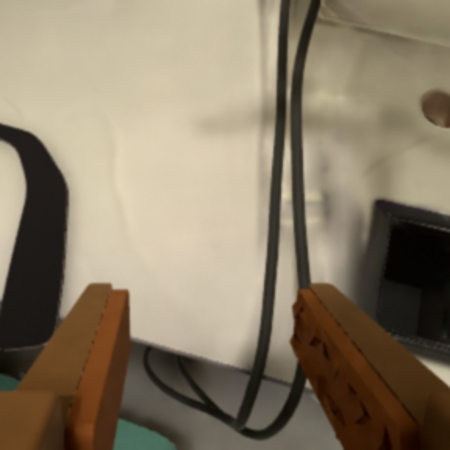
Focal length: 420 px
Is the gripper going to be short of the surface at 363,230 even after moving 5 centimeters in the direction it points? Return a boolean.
True
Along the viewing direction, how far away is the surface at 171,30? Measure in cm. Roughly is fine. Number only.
23
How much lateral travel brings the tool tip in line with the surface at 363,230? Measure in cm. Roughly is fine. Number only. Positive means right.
+8
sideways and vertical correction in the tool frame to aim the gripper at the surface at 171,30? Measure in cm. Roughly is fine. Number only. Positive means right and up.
(-1, +8)
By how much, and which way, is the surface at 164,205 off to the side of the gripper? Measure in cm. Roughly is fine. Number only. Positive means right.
-1
